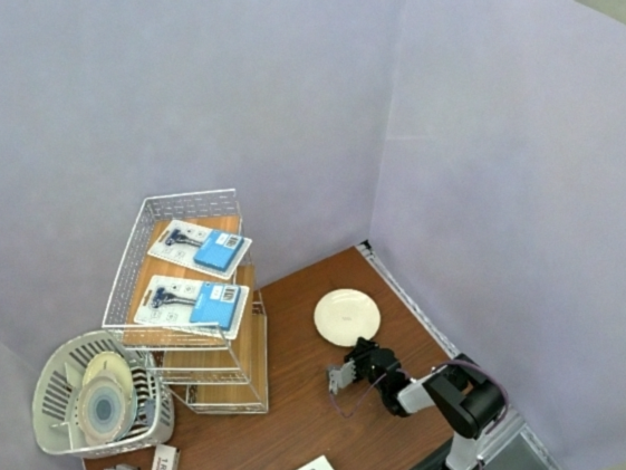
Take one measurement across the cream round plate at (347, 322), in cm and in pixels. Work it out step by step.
Actual size: about 19.7 cm
Edge pixels: (314, 317), (380, 317)
Apparent size = 380 - 314 = 66 px
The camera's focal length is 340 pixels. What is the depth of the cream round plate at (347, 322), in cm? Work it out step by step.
Distance = focal length * actual size / apparent size = 340 * 19.7 / 66 = 101.5 cm
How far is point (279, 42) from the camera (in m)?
0.56
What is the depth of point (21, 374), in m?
0.62
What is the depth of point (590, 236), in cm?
50.1
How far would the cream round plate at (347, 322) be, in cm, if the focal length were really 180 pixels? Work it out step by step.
Distance = focal length * actual size / apparent size = 180 * 19.7 / 66 = 53.7 cm
